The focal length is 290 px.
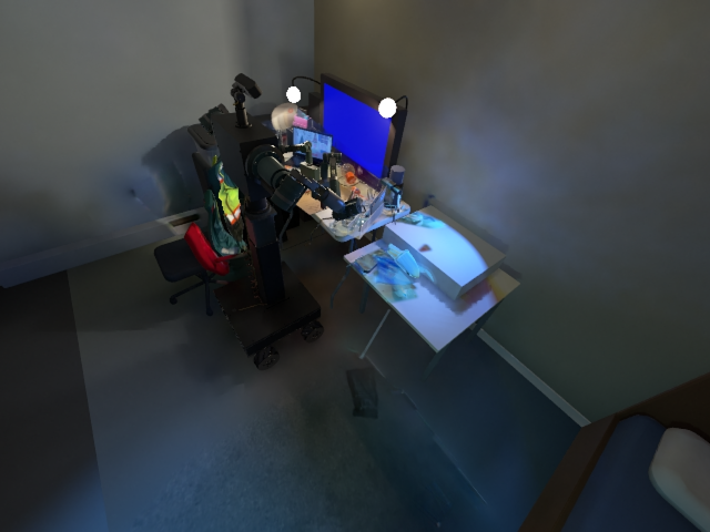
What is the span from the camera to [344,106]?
1.937m

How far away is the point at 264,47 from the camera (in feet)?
7.532

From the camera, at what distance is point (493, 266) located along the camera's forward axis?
1667 millimetres

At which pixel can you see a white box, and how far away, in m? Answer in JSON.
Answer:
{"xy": [474, 257], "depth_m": 1.677}

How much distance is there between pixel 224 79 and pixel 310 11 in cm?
90.2

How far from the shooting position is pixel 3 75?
1597 mm

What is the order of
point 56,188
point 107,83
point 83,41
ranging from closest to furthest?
point 83,41, point 107,83, point 56,188

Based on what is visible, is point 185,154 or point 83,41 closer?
point 83,41

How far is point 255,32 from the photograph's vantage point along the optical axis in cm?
220.1

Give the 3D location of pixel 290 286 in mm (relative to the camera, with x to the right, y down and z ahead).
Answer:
(-486, 154, 2110)

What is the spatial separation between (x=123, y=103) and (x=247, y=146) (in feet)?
5.302

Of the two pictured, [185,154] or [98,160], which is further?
[185,154]

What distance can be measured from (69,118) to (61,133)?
0.119 meters

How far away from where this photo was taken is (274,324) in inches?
73.91

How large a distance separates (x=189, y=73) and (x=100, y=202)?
1.220 metres

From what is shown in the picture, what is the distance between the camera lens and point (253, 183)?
1.230 m

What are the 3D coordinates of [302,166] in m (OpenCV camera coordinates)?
(-0.349, -0.645, 1.862)

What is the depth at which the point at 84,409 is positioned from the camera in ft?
5.458
